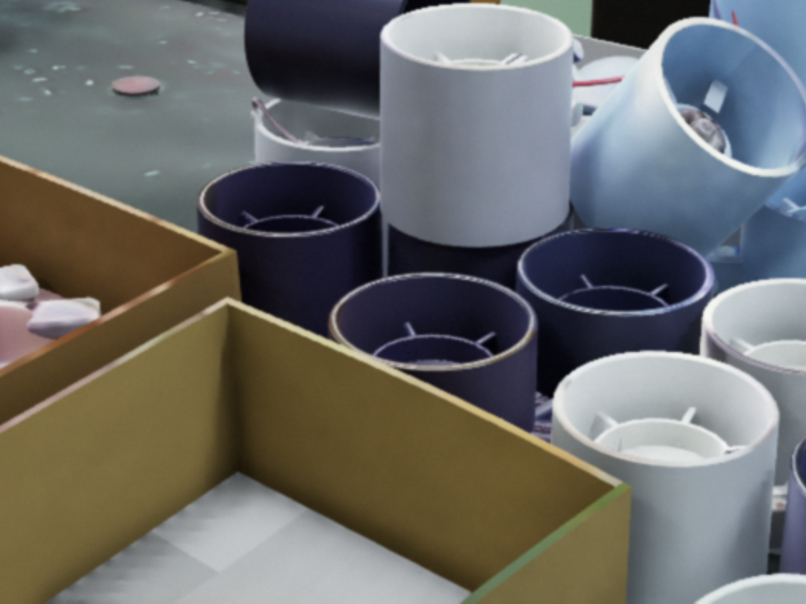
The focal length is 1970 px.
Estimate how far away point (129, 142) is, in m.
0.777
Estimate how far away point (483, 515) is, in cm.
48.9
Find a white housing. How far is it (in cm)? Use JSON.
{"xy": [452, 88], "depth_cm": 55.0}
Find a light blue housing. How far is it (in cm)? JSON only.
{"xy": [686, 152], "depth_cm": 55.9}
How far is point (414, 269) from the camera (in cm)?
58.3
